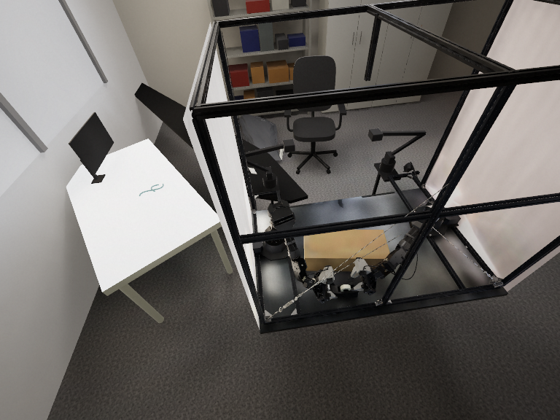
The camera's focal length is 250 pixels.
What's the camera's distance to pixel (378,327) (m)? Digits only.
1.84
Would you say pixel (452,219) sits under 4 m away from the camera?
Yes.
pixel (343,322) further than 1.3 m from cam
Yes.
